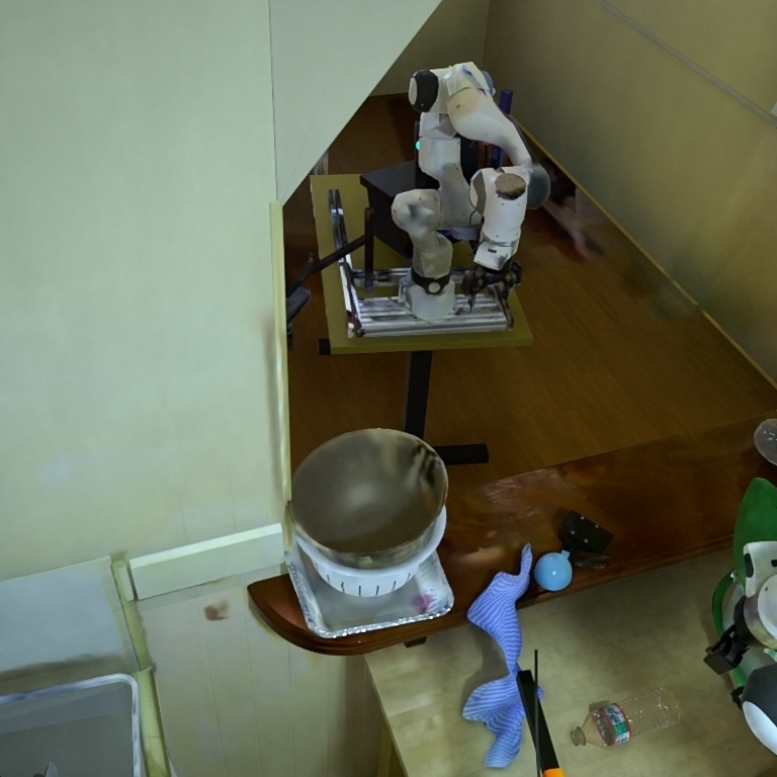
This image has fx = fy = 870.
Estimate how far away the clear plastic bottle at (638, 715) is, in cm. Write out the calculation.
Physical size ≈ 19.5 cm
Edges: (571, 739), (676, 702)
Size in pixels = √((676 − 571)² + (739 − 702)²) = 111 px
Distance = focal length × physical size ÷ size in pixels = 870 × 19.5 ÷ 111 = 152.8 cm
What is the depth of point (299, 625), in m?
1.489
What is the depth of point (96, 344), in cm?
110.1
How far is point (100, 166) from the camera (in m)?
0.949
